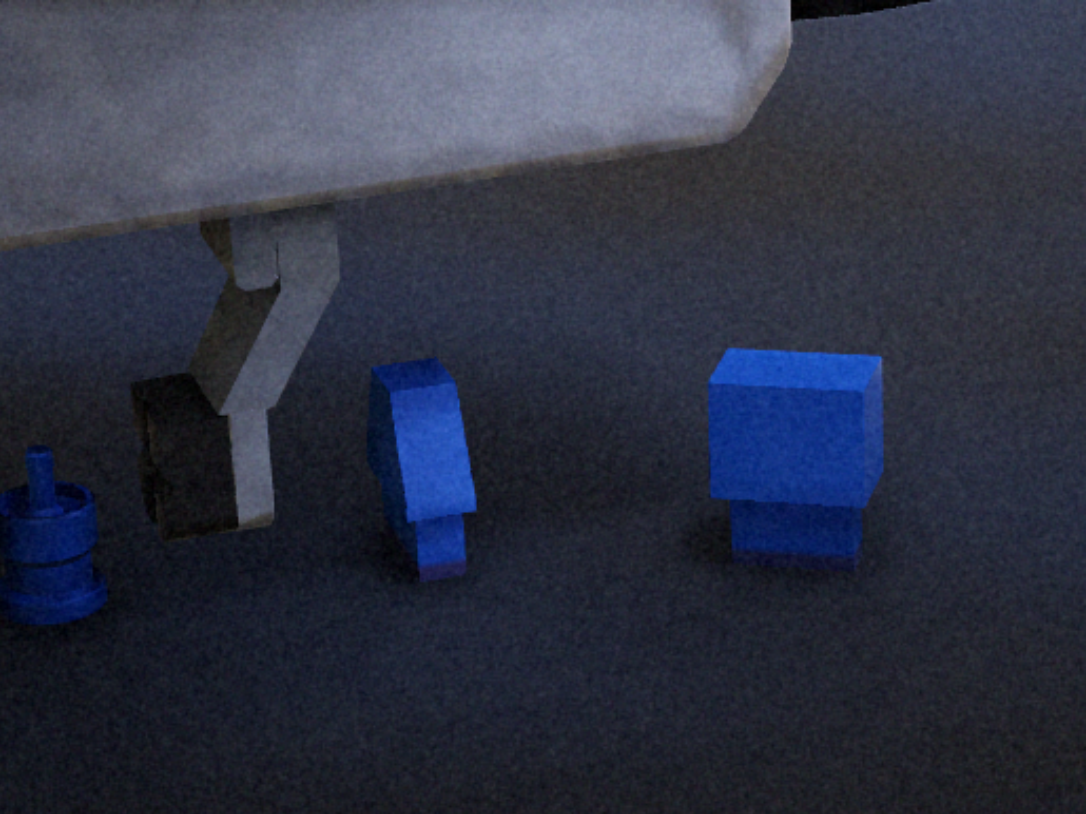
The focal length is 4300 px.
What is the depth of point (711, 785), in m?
0.515
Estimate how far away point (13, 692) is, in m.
0.547
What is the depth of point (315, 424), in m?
0.625
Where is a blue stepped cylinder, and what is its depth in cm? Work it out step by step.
Pixel: (64, 591)
Endpoints: (46, 445), (51, 625)
Apparent size = √((51 - 46)² + (625 - 445)²) = 180 px
True size ≈ 2.4 cm
Depth = focal length · true size / apparent size = 4300 · 2.4 / 180 = 57.3 cm
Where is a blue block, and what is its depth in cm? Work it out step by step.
Pixel: (410, 462)
Endpoints: (401, 362), (438, 579)
Apparent size = √((438 - 401)² + (579 - 362)²) = 220 px
True size ≈ 2.9 cm
Depth = focal length · true size / apparent size = 4300 · 2.9 / 220 = 56.7 cm
